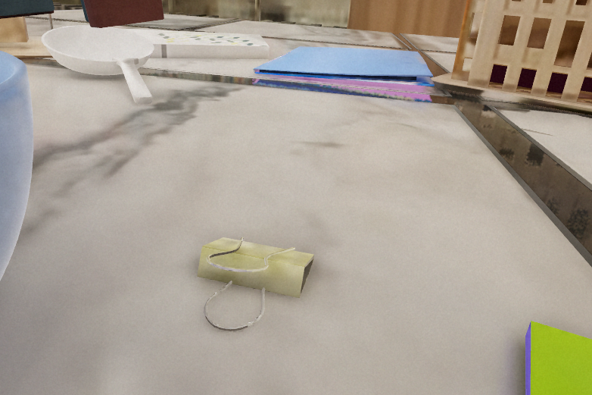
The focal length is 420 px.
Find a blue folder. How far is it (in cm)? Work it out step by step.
Location: (304, 65)
Edges: (275, 58), (429, 69)
Size in the image = sqrt((429 - 275)^2 + (69 - 58)^2) = 154 px
Real size ≈ 23.1 cm
Depth = focal length * real size / size in the image = 420 * 23.1 / 154 = 63.0 cm
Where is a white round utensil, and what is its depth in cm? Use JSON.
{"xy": [78, 51], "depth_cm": 51.3}
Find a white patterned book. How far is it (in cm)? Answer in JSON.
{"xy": [219, 44], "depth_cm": 66.4}
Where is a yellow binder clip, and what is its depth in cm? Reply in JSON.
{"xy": [233, 268], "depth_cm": 12.6}
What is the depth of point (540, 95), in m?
0.50
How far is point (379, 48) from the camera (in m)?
0.99
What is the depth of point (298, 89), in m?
0.48
